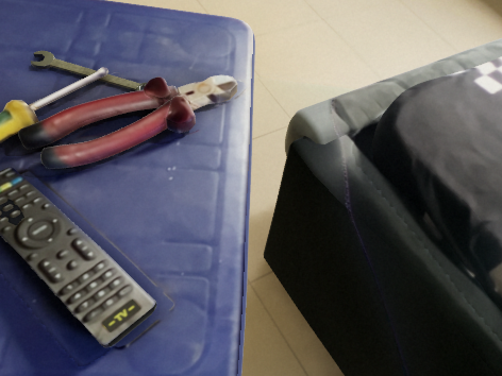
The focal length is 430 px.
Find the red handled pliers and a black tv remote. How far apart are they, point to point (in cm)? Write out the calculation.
Red handled pliers: pixel (161, 97), depth ≈ 38.9 cm
Black tv remote: pixel (89, 267), depth ≈ 30.0 cm
Gap across the image ≈ 14.9 cm
Depth gap = 38.9 - 30.0 = 8.9 cm
Distance = sqrt(gap across the image^2 + depth gap^2) = sqrt(14.9^2 + 8.9^2) = 17.4 cm
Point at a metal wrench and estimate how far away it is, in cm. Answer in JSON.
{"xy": [52, 63], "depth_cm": 41.0}
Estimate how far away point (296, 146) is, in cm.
71.2
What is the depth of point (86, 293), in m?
0.290
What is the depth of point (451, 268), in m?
0.619
